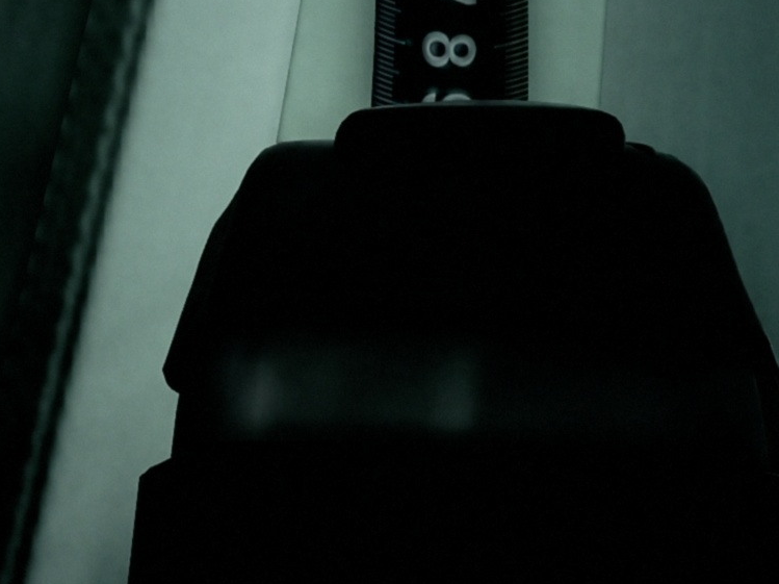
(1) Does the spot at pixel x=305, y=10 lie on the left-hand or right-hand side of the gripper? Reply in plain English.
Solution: Left.
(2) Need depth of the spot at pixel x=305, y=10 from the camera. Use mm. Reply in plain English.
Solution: Approximately 171 mm.
